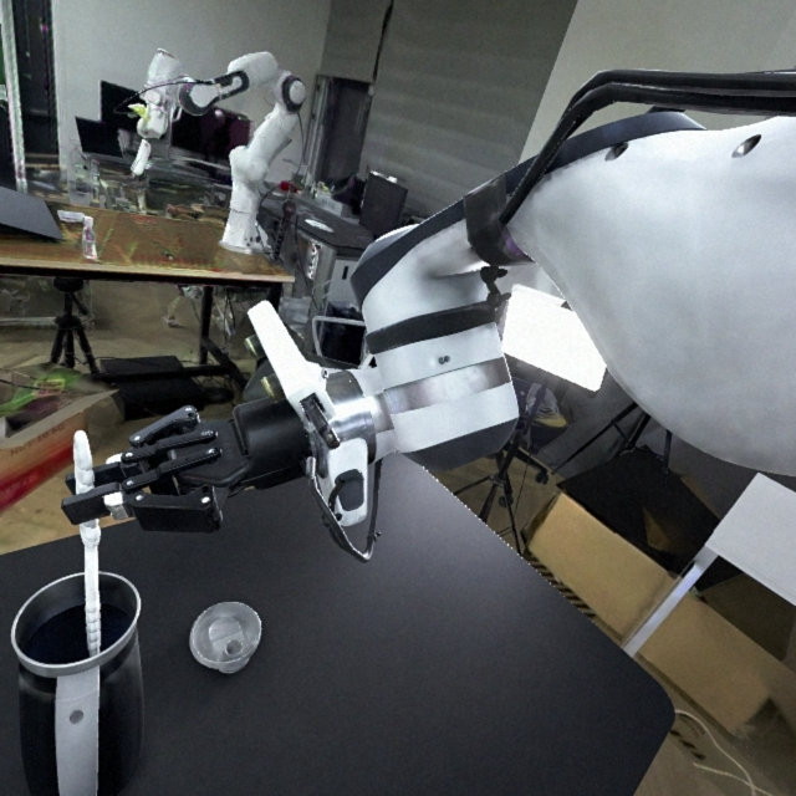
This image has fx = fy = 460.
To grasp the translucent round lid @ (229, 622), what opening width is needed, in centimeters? Somewhere near 8.7 centimeters.
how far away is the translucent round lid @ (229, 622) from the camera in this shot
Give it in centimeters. The depth is 61.1 centimeters.
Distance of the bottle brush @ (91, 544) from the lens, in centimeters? That's 36.0 centimeters.
